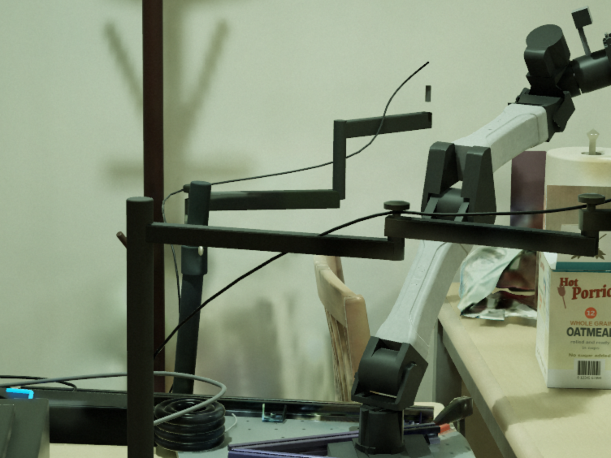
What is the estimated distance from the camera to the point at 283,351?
12.047ft

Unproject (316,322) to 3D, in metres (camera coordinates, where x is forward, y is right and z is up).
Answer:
(3.664, 0.022, -0.186)

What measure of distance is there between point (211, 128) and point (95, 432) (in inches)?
40.95

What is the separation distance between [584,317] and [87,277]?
116.1 centimetres

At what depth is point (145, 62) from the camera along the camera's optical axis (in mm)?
3163

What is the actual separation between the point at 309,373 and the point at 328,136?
0.479m

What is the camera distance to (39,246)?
11.831 feet

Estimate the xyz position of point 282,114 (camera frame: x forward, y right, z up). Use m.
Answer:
(3.580, -0.045, 0.221)

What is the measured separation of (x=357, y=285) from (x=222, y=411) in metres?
1.059

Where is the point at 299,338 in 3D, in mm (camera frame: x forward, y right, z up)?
(3668, -12, -217)

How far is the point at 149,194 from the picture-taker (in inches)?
126.14

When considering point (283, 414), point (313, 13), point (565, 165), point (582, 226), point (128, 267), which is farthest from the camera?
point (313, 13)

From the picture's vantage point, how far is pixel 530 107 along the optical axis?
9.048 ft

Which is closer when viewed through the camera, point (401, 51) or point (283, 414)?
point (283, 414)

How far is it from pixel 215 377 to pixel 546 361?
97.2 centimetres

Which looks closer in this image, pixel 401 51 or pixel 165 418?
pixel 165 418

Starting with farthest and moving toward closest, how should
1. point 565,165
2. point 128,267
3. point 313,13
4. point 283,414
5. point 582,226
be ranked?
point 313,13 → point 565,165 → point 283,414 → point 128,267 → point 582,226

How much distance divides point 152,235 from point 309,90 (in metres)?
1.441

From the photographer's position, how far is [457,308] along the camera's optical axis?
3376 mm

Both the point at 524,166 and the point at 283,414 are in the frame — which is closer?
the point at 283,414

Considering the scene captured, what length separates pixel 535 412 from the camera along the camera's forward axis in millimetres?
2738

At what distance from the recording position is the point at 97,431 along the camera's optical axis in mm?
2668

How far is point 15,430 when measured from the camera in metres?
2.440
